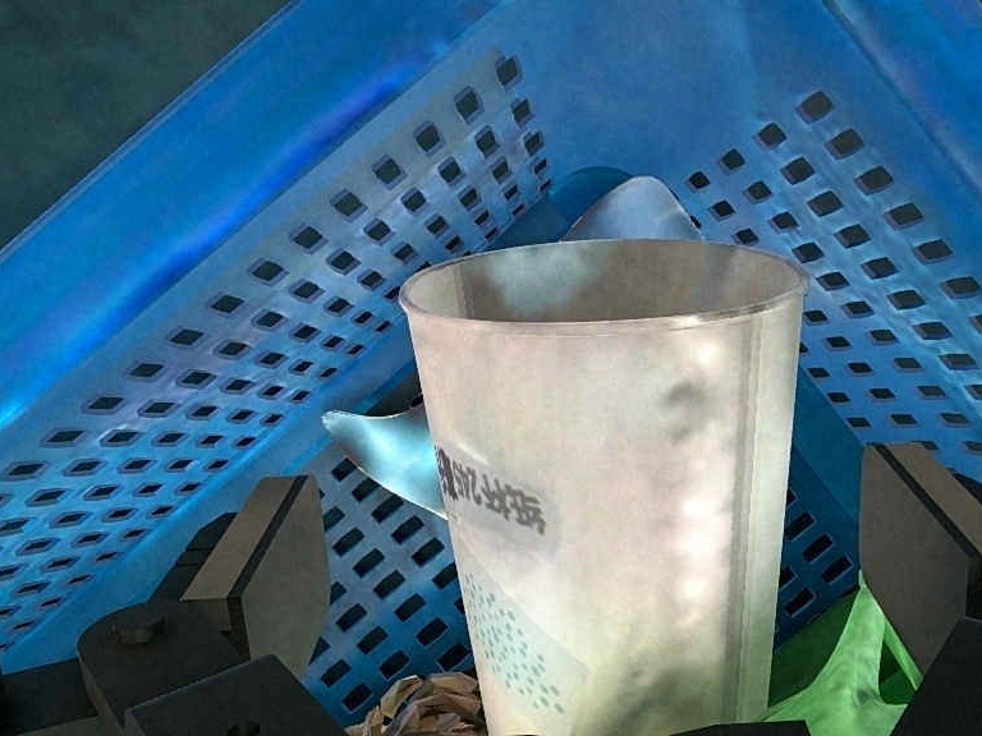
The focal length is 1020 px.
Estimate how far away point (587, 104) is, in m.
0.18
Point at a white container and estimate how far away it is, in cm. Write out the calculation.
Position in the image: (655, 532)
Edges: (441, 486), (787, 486)
Apparent span = 787 − 441 = 346 px
True span ≈ 5.9 cm
Depth = focal length × true span / apparent span = 1020 × 5.9 / 346 = 17.4 cm
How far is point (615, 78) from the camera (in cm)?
17.7
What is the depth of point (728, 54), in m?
0.16
